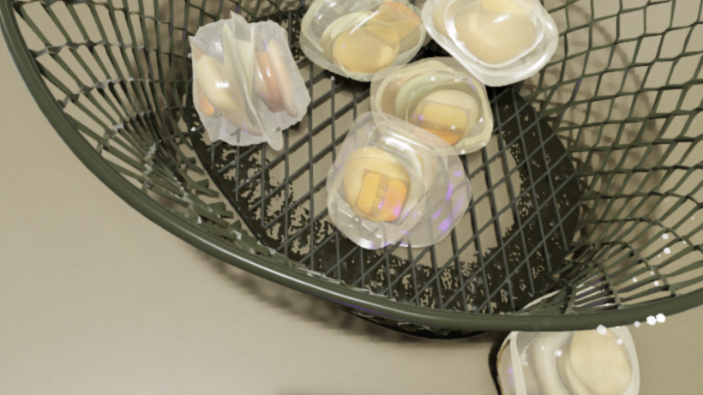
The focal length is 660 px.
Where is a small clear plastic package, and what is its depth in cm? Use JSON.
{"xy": [372, 196], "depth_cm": 20.5}
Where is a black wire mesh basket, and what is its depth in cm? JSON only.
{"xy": [295, 278], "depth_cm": 11.0}
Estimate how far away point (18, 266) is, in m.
0.199
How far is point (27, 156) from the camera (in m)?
0.216
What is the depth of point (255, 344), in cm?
20.3
